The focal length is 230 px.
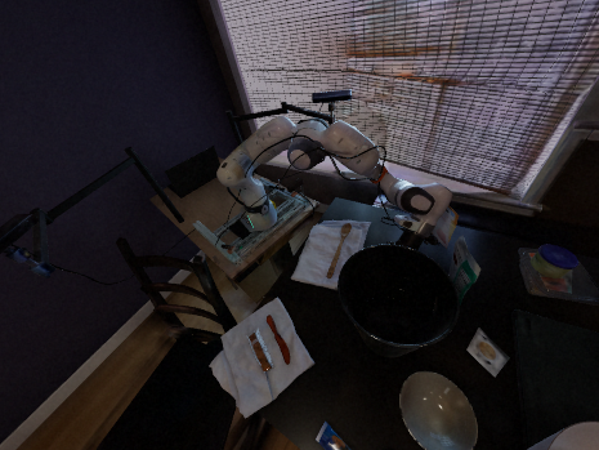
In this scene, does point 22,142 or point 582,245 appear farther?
point 582,245

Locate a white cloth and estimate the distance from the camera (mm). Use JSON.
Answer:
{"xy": [256, 392], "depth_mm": 698}

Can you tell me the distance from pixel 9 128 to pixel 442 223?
1908mm

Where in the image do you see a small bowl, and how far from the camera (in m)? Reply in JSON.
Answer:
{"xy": [429, 405], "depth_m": 0.619}

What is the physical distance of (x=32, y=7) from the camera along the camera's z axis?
3.296 ft

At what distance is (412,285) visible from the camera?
2.304 ft

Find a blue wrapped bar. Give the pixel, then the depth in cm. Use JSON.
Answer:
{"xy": [343, 449], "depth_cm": 58.3}

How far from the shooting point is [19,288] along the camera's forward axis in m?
1.225

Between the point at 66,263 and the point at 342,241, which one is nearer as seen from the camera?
the point at 342,241

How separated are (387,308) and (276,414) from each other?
0.465m

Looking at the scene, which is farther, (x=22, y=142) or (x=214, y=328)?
(x=214, y=328)

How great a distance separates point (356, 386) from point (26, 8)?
1.941 meters

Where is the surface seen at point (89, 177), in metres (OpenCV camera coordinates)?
(-1.176, -0.271, 1.327)

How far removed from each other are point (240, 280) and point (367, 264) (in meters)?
1.294

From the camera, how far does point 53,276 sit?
1.322 metres

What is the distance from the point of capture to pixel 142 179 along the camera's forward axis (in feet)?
5.109

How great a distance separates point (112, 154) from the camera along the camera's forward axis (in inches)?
54.52

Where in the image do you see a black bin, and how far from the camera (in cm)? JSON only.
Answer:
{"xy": [367, 289], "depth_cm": 76.7}

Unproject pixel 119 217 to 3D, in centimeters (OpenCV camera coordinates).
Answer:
(-114.4, -5.3, 150.7)

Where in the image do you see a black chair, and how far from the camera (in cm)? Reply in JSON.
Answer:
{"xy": [188, 417], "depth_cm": 96.4}

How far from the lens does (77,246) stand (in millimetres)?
1374

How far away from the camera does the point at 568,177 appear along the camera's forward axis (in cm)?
113.0
